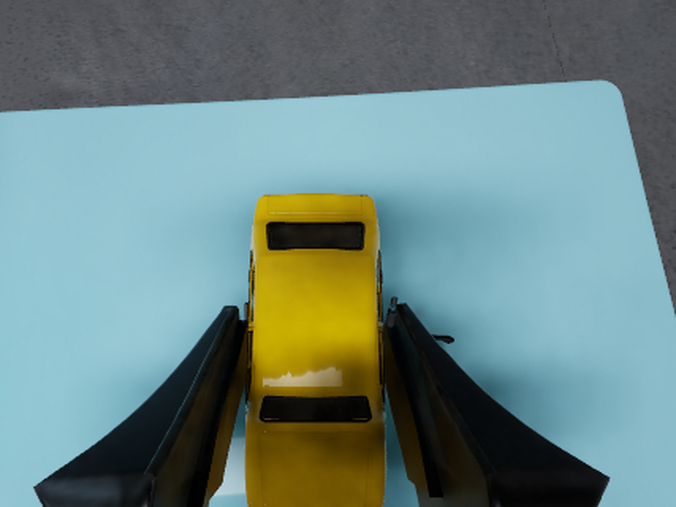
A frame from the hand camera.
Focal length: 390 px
Question: how far the yellow toy car at (338, 460) from pixel (501, 16)
Roughly is fine. Use a full sentence.
Answer: The distance separating the yellow toy car at (338, 460) and pixel (501, 16) is roughly 14 inches.

Question: Of the two, the yellow toy car at (338, 460) and pixel (458, 203), which is closest to the camera? Use a full sentence.
Answer: Between the yellow toy car at (338, 460) and pixel (458, 203), the one closer to the camera is the yellow toy car at (338, 460).

Question: Give the depth of pixel (366, 274) relative to the camera. Roughly is fine. Tell me briefly.
Answer: The camera sees pixel (366, 274) at a depth of 5 inches.

Question: distance from pixel (534, 279) to pixel (366, 274)? Roughly is fine. Use a full sentence.
Answer: Measured in 3D, the distance from pixel (534, 279) to pixel (366, 274) is 4 inches.

Question: Does the camera see pixel (534, 279) from a shorter distance than pixel (501, 16)? (Y/N)
Answer: Y

